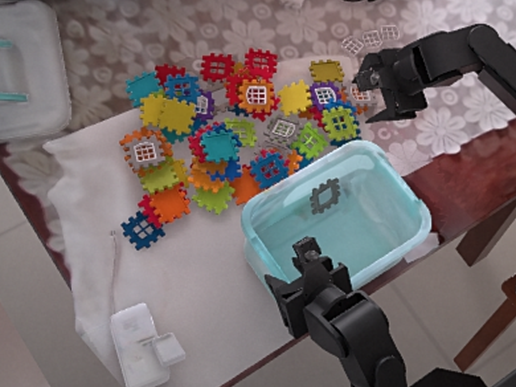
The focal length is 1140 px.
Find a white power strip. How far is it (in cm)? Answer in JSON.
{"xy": [138, 326], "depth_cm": 162.6}
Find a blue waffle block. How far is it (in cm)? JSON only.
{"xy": [151, 237], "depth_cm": 172.7}
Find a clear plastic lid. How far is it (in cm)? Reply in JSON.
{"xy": [8, 94], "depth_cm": 178.8}
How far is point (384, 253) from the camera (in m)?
1.786
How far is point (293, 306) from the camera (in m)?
1.487
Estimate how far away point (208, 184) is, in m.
1.770
